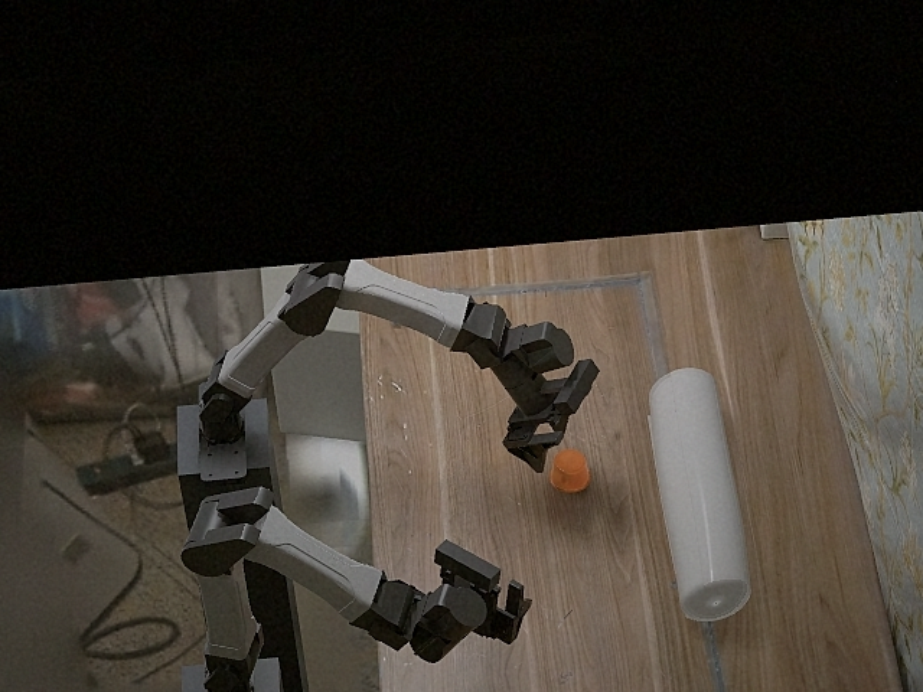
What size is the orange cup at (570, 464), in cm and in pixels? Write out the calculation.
True size ~ 6.4 cm
Opposite edges: (570, 449), (570, 492)
Size in the image = 492 - 449 = 43 px
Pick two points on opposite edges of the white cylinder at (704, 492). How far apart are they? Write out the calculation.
True size ~ 11.2 cm
Opposite edges: (661, 501), (735, 487)
Size in the image = sqrt((735 - 661)**2 + (501 - 487)**2) = 75 px
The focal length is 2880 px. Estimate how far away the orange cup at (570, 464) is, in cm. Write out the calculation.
Distance from the camera = focal length * true size / size in the image = 2880 * 6.4 / 43 = 428.7 cm
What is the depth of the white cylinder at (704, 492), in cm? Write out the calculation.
Distance from the camera = focal length * true size / size in the image = 2880 * 11.2 / 75 = 430.1 cm
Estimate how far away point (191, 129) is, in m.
2.584
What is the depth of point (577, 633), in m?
4.154
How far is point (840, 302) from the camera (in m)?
4.132
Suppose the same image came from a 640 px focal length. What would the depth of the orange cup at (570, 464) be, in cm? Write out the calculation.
Distance from the camera = focal length * true size / size in the image = 640 * 6.4 / 43 = 95.3 cm
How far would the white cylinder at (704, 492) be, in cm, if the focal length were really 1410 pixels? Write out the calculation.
Distance from the camera = focal length * true size / size in the image = 1410 * 11.2 / 75 = 210.6 cm
